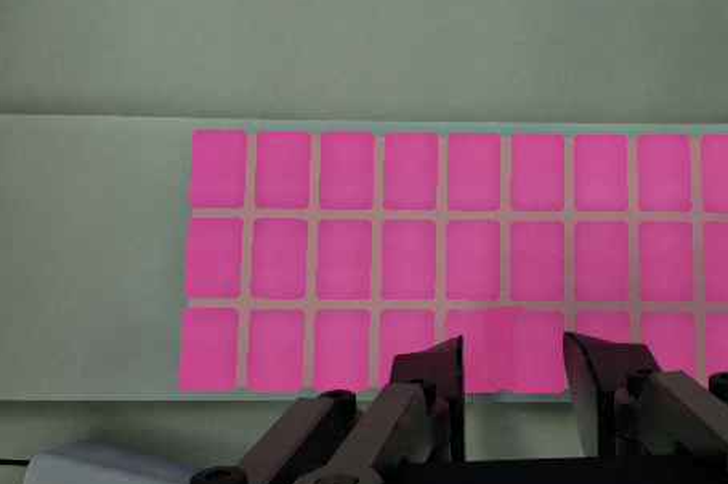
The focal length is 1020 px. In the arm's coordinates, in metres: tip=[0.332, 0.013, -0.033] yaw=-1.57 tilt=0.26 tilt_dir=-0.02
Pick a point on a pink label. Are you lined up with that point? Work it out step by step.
Pink label: pixel (494, 335)
Spot straight below the gripper: (512, 346)
Offset right in the picture ≈ -0.004 m
Offset up in the picture ≈ 0.003 m
Picture right, in the arm's axes = (cos(yaw), sin(yaw)) = (cos(-1.57), sin(-1.57)) = (0.001, -1.000)
Picture up, in the arm's axes = (-sin(yaw), cos(yaw)) = (1.000, 0.001)
Move = offset right · picture right + offset up · picture up = -0.004 · (0.001, -1.000) + 0.003 · (1.000, 0.001) = (0.003, 0.004) m
New position = tip + move = (0.332, 0.013) + (0.003, 0.004) = (0.335, 0.017) m
Distance to move = √(0.003² + 0.004²) = 0.005 m
Lined up (within 0.02 m)? 0.005 < 0.02, so yes
